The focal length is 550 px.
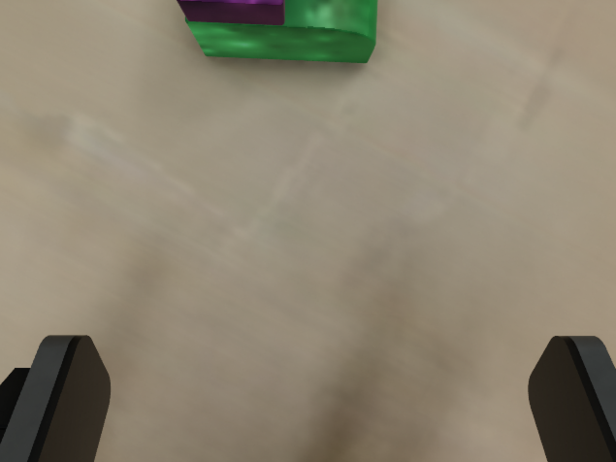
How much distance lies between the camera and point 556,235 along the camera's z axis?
21.5 centimetres

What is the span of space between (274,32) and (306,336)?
11.2 cm

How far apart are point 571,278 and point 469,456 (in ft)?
0.267

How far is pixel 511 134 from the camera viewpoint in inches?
8.39

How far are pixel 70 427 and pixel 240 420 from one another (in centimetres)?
13.0

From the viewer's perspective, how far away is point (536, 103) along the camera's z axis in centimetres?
21.3

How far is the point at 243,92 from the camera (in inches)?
8.26

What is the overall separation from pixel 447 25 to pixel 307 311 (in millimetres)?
123

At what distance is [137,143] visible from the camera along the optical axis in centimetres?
21.0

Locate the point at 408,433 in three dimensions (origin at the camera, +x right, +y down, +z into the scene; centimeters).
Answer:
(4.0, 8.0, 21.7)

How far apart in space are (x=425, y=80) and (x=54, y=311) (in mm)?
169

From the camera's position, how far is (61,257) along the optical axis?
0.691 ft

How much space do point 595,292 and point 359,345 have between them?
0.311 feet

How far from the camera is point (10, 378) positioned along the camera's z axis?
0.095m

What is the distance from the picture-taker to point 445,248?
0.214 metres

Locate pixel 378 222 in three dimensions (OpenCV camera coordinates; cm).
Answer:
(2.8, -0.3, 21.3)

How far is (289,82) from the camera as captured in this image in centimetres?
21.0

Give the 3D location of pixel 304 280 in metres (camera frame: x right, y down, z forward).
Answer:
(-0.002, 0.019, 0.213)
